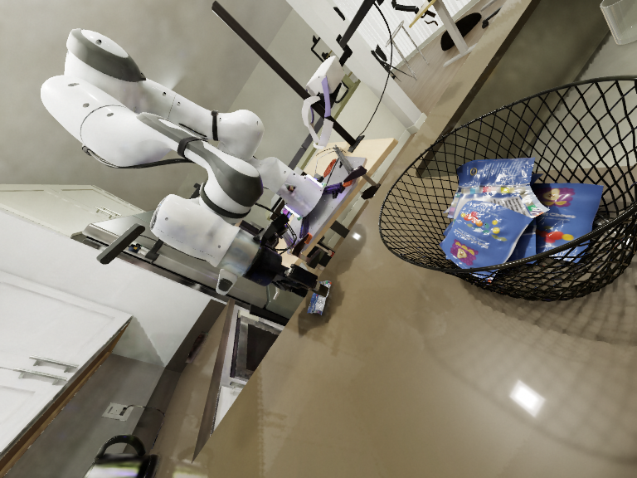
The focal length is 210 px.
Query: Which one is more distant from the lens: the sachet at x=490, y=187 or the black basket at x=622, y=266?
Result: the sachet
Query: Has the blue sachets at x=470, y=246 got more than 0.1 m of space between it and the camera? Return a boolean.
Result: true
Query: How far does the blue sachets at x=470, y=246 sit from the black basket at x=622, y=266 in metres?
Result: 0.096 m
